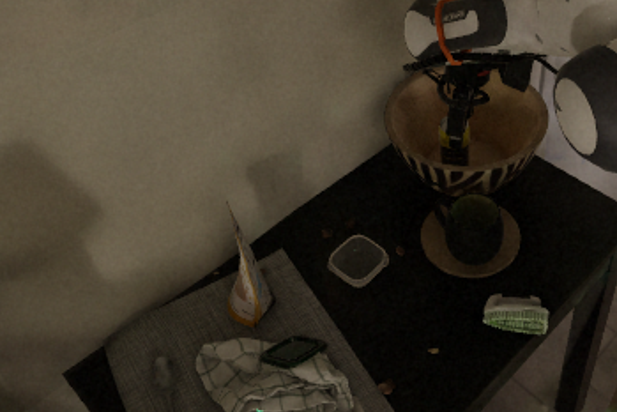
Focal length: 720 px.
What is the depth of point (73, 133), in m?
0.97
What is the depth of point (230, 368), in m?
1.12
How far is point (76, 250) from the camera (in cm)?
106.4
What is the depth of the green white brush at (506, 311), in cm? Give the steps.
Real size ≈ 10.3 cm
Endpoints: (484, 308), (547, 317)
Apparent size = √((547 − 484)² + (317 − 308)²) = 64 px
Distance = focal length × real size ÷ apparent size = 720 × 10.3 ÷ 64 = 115.9 cm
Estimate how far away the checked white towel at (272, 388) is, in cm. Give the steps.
Real size ≈ 25.1 cm
Endpoints: (199, 373), (353, 405)
Apparent size = √((353 − 199)² + (405 − 373)²) = 157 px
Distance = focal length × real size ÷ apparent size = 720 × 25.1 ÷ 157 = 115.1 cm
